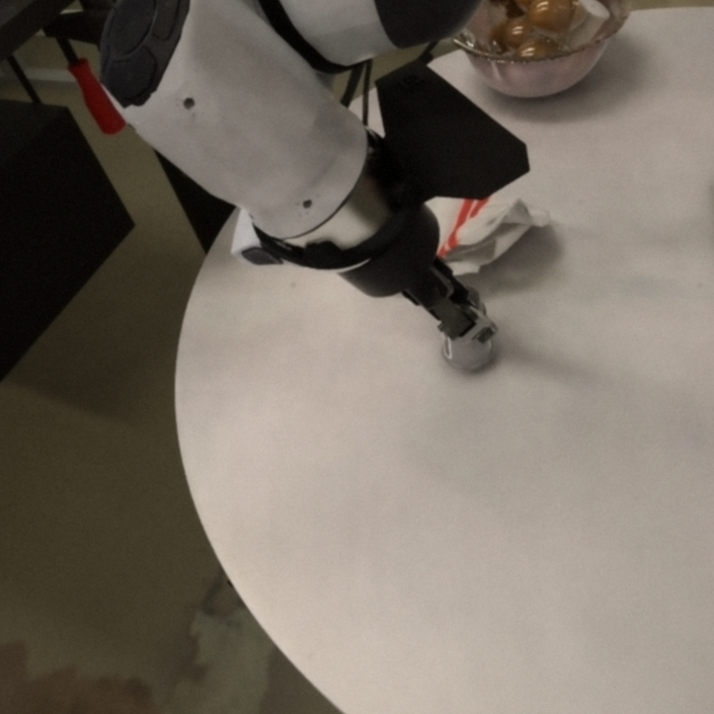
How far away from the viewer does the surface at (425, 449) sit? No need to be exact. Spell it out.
Two feet
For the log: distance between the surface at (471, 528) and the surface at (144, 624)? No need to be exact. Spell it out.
Three feet
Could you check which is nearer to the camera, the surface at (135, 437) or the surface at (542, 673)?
The surface at (542, 673)
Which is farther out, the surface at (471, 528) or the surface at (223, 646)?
The surface at (223, 646)
